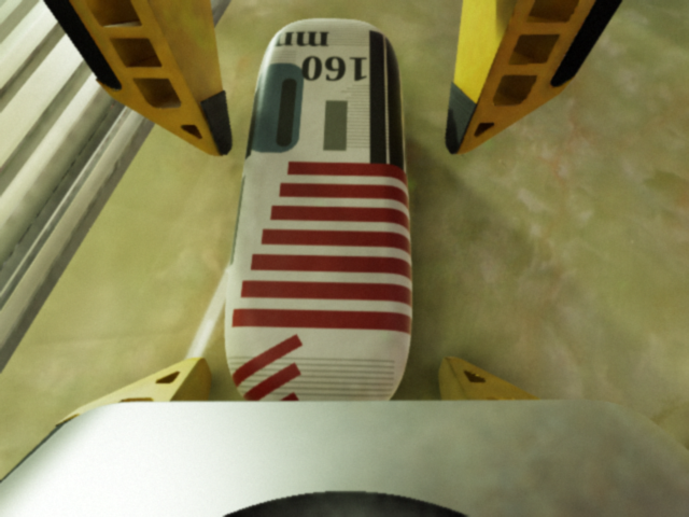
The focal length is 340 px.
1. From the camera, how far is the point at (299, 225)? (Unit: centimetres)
10.5
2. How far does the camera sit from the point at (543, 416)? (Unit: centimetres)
1.9
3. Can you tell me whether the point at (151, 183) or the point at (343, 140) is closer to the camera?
point at (343, 140)
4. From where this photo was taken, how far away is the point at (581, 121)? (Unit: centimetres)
16.9
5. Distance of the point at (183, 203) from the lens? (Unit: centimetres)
15.3
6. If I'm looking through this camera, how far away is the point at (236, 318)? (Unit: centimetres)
9.7
